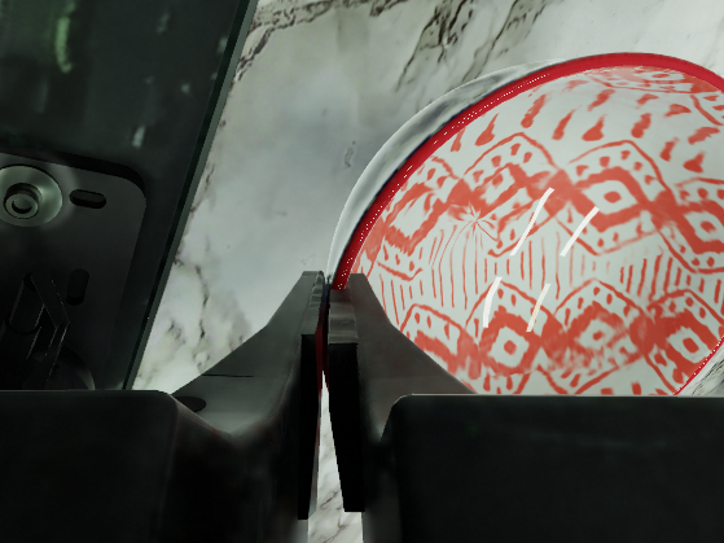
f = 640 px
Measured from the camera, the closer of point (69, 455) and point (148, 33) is point (69, 455).
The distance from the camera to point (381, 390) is 0.08 m.
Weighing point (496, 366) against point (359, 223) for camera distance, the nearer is point (359, 223).
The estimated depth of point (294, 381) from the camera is 0.10 m.
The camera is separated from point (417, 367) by 0.09 m.
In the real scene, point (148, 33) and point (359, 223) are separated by 0.10 m, point to point.
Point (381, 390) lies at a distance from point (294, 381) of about 0.02 m.
